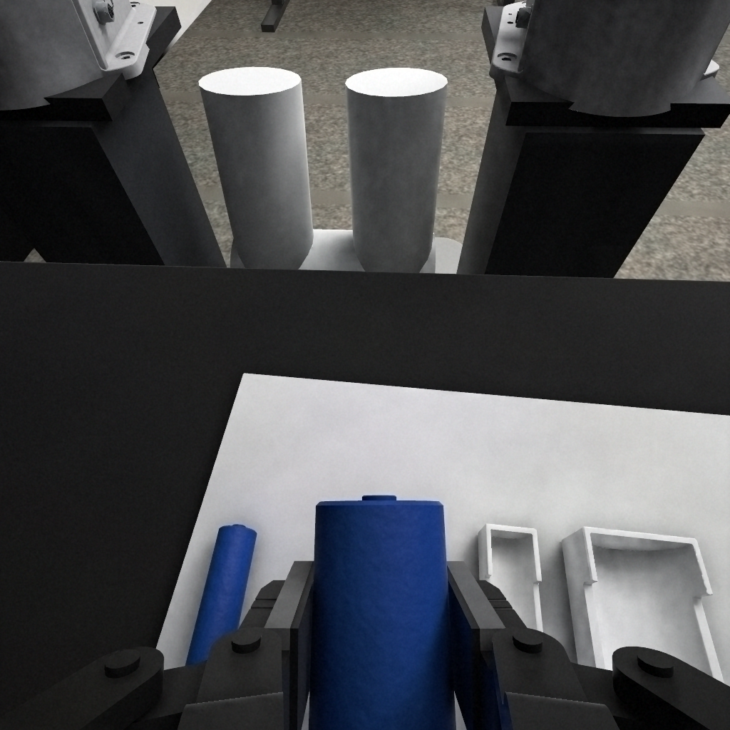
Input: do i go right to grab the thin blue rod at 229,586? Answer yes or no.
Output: no
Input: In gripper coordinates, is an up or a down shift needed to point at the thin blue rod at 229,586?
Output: down
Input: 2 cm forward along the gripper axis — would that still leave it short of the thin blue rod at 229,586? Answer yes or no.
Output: yes
